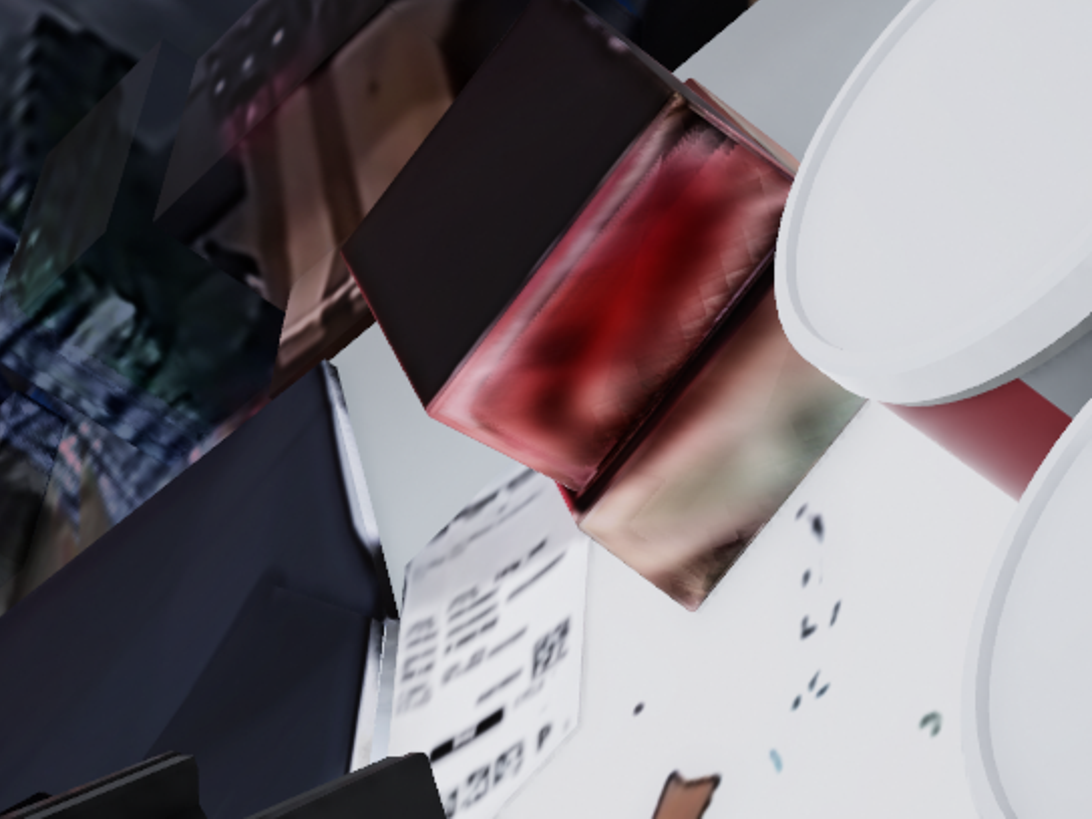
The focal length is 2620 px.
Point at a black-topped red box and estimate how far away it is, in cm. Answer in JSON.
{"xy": [521, 306], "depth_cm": 97.1}
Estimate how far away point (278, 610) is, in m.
1.300
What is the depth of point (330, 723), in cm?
118.5
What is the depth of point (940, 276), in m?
0.639
